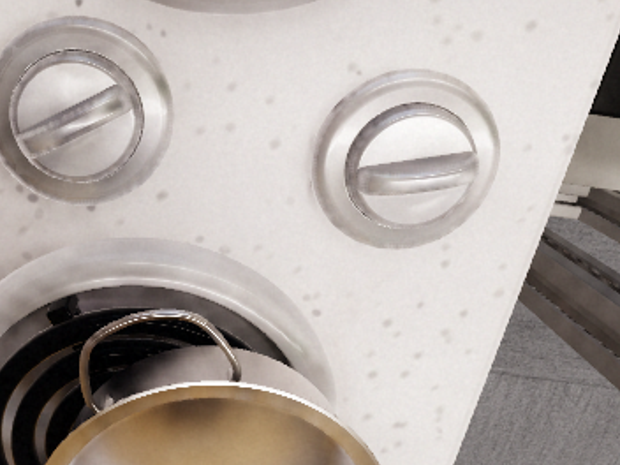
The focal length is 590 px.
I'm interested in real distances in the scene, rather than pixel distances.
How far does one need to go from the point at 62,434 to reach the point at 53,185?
0.076m

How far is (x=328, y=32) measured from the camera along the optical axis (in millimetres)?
162

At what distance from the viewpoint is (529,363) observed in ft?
3.188

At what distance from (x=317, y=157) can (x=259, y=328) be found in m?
0.053

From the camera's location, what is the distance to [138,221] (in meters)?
0.170

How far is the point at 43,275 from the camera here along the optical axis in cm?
16.0

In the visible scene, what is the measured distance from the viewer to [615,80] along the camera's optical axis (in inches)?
15.73

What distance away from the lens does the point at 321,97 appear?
0.552 ft

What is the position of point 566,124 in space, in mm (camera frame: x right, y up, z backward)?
(66, 31, -188)

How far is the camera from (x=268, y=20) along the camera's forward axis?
0.157m

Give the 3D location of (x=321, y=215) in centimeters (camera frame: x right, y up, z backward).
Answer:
(-0.1, 0.5, -18.2)

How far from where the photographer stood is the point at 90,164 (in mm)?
150

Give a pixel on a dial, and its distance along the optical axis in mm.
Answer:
(428, 175), 162 mm

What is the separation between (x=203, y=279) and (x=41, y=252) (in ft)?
0.165
